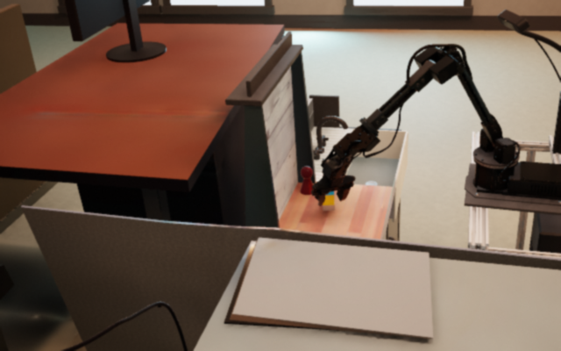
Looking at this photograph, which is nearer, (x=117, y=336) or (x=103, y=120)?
(x=117, y=336)

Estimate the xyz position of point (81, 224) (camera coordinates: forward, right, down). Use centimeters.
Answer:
(136.9, -40.6, 9.9)

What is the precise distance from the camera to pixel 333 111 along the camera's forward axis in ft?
6.611

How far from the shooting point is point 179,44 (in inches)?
90.87

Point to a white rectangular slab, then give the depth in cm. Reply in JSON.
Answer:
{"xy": [278, 286], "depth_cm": 107.9}

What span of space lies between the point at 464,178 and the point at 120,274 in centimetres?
177.2

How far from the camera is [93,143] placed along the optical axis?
162.5 centimetres

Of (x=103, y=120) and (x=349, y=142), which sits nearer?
(x=349, y=142)

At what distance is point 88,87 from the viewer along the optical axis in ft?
6.504

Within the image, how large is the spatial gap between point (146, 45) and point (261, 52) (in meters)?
0.411

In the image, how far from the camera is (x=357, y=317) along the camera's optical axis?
1.001m

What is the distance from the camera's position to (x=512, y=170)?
148.2 cm

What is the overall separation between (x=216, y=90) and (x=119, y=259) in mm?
652

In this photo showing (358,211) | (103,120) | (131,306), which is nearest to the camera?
(131,306)

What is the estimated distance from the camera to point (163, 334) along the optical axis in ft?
5.056

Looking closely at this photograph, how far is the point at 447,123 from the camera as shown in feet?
10.840

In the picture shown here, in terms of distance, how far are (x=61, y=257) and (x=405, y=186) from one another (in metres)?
1.657

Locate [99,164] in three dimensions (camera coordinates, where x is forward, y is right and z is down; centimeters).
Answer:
(152.1, -41.0, -2.5)
